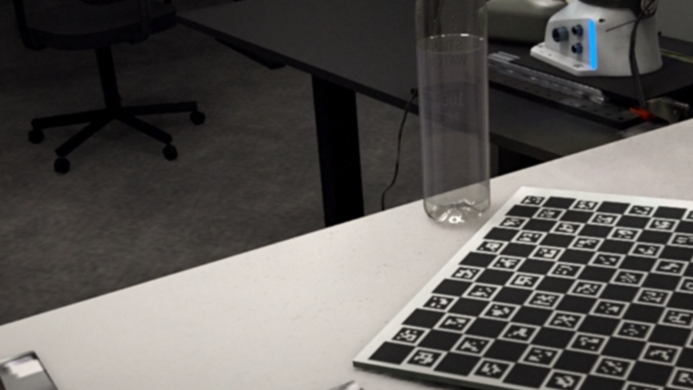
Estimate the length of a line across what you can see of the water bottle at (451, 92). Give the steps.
Actual span ≈ 7.1 cm
Edges: (418, 93), (488, 91)
Apparent span = sqrt((488 - 418)^2 + (93 - 91)^2) = 70 px
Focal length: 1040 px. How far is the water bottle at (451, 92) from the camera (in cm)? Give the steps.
Depth = focal length * actual span / apparent span = 1040 * 7.1 / 70 = 105.5 cm
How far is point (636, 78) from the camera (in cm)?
152.9
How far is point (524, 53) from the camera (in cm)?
189.9
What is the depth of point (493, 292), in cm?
95.0
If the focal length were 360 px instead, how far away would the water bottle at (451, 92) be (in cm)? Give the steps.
Depth = focal length * actual span / apparent span = 360 * 7.1 / 70 = 36.5 cm
